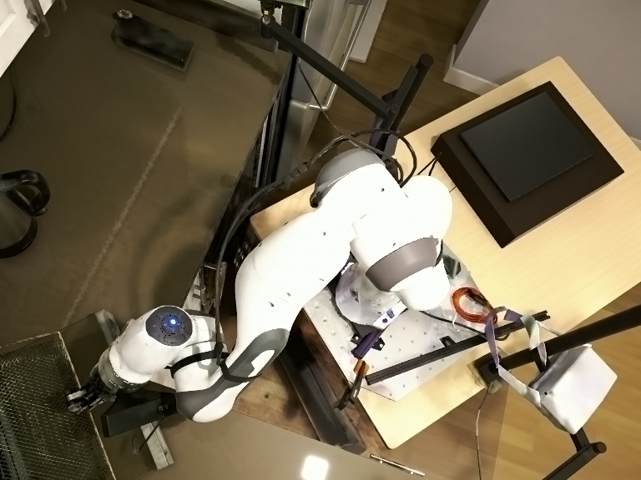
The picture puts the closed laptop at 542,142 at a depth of 165 cm.
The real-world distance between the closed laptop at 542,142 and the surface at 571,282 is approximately 40 cm.
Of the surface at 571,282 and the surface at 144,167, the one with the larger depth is the surface at 571,282.
